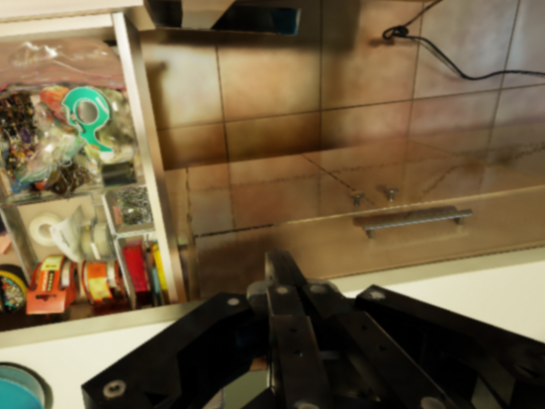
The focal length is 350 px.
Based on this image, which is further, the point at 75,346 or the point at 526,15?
the point at 526,15

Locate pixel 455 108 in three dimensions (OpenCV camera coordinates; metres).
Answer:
(0.693, -0.360, 1.482)

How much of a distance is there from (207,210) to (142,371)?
2.400 ft

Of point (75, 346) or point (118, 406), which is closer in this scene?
point (118, 406)

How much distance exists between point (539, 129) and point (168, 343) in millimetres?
1598

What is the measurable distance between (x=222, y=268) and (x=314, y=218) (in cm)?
24.7

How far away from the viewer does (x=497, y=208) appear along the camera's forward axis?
0.723 meters

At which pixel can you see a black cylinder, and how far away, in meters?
(127, 168), 0.508 meters

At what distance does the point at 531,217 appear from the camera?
26.64 inches

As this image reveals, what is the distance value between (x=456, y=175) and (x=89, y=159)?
84.0 cm

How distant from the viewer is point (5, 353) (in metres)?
0.391

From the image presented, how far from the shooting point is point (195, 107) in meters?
1.238

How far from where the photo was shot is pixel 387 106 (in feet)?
4.629

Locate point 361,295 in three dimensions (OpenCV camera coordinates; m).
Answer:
(0.030, 0.032, 0.122)

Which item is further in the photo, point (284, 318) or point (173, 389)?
point (284, 318)

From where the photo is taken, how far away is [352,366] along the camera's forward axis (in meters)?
0.100

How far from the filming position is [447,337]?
0.107m

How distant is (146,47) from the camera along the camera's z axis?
1141 millimetres
